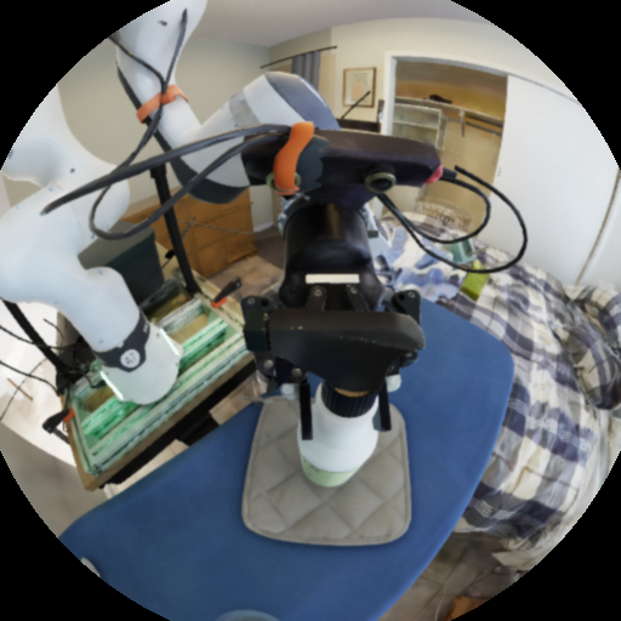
Q1. Need depth of the surface at (86, 347) from the camera.
A1. Approx. 42.4 centimetres

Q2. What's the straight distance from the surface at (416, 148) over to the yellow-green box at (471, 281)?
A2. Approx. 88.4 centimetres

Q3. What depth does the camera see the plaid pillow at (573, 346) at?
A3. Approx. 52.4 centimetres

Q4. Depth of the surface at (501, 248) from the viewer?
A4. Approx. 134.4 centimetres

Q5. 50 centimetres — is the surface at (286, 462) closer than that to the camera?
A5. Yep

Q6. Need depth of the yellow-green box at (471, 281) from the camera.
A6. Approx. 78.8 centimetres

Q7. Can you measure the surface at (477, 393) to the plaid pillow at (573, 346)?
A7. Approx. 83.0 centimetres

Q8. From the camera's viewpoint, is the surface at (332, 251) closer in than the surface at (477, 393)?
A8. Yep

